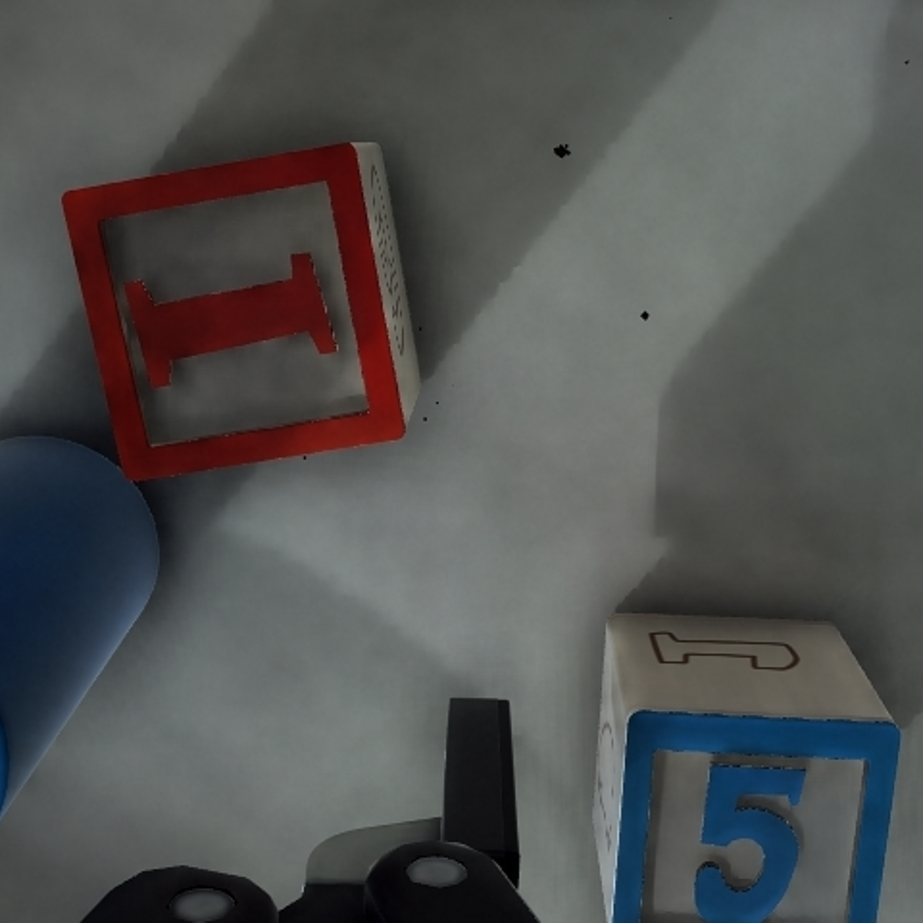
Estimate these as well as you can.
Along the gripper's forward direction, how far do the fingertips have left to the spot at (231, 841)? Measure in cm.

1.8 cm

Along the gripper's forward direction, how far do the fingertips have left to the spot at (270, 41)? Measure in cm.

1.8 cm

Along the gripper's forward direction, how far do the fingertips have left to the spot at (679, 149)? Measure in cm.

1.7 cm

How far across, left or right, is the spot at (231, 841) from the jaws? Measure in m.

0.060 m left

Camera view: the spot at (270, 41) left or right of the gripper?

Left

